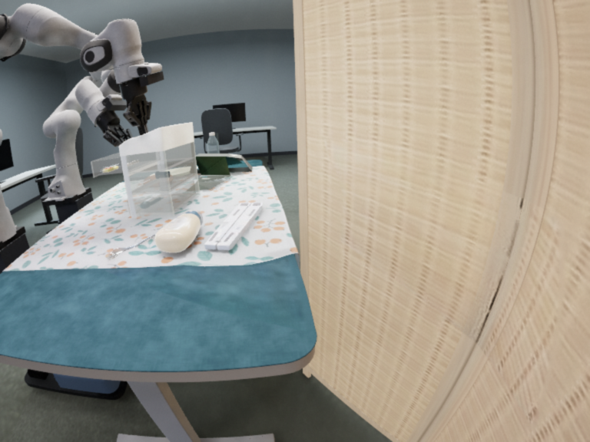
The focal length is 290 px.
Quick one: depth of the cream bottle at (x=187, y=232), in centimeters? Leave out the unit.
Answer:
55.1
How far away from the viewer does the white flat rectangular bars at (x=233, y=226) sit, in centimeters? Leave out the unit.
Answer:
63.6
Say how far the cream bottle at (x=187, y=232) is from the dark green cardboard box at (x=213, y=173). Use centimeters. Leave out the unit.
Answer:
70.0
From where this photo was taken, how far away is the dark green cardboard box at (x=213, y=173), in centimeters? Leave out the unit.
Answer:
119.9
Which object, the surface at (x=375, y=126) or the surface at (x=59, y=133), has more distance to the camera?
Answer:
surface at (x=59, y=133)
